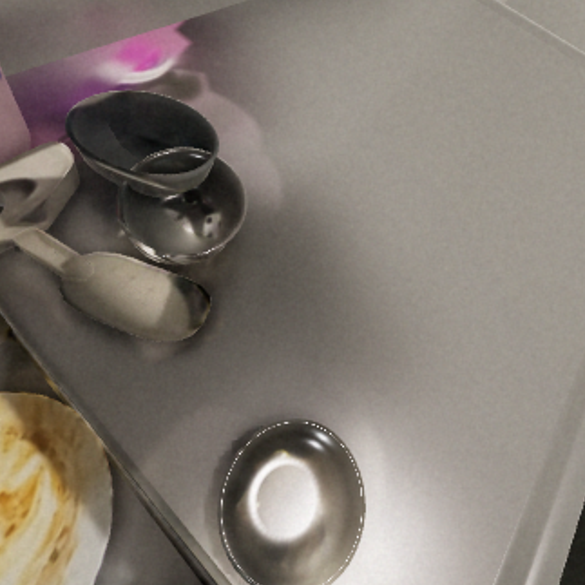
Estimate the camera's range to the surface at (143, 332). 28.4 centimeters.
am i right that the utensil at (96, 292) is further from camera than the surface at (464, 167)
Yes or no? No.
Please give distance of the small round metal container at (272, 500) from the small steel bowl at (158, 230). 19.8 centimeters.
